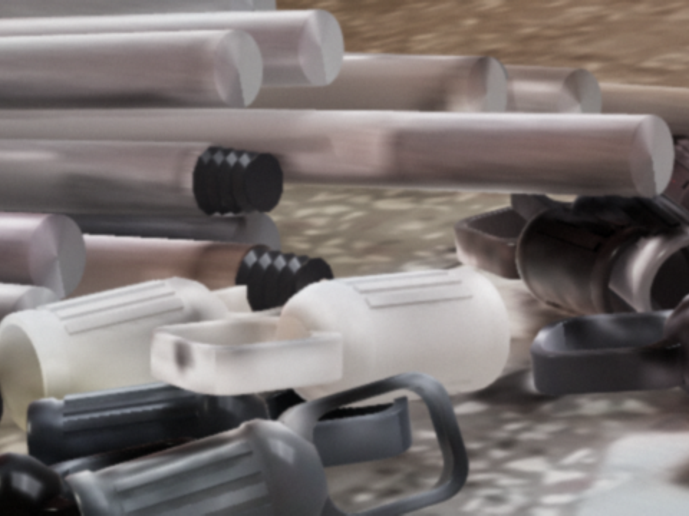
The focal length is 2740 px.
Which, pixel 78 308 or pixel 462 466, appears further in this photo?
pixel 78 308

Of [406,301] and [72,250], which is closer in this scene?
[406,301]

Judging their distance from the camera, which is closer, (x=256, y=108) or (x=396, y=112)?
(x=396, y=112)

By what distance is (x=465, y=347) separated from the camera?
59.8 cm

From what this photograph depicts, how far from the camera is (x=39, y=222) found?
0.659 metres

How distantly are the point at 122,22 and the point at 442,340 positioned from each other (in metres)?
0.218

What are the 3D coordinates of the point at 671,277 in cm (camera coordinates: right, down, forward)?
(8.1, 0.5, 68.4)

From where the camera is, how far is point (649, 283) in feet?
2.171

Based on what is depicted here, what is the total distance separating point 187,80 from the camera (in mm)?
718

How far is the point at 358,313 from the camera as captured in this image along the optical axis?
0.581m

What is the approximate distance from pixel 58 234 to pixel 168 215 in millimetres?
79

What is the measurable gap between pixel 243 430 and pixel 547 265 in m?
0.152

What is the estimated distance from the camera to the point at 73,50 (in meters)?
0.744

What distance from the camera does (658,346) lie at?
24.40 inches

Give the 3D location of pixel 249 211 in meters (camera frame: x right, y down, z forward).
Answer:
(-0.025, -0.012, 0.725)

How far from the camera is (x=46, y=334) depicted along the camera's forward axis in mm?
609

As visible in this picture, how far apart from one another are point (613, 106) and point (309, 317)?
26.8 cm

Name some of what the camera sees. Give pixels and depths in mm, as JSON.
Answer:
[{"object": "white plastic cap", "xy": [462, 320], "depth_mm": 598}, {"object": "loose dark hanger", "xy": [257, 455], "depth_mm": 554}]
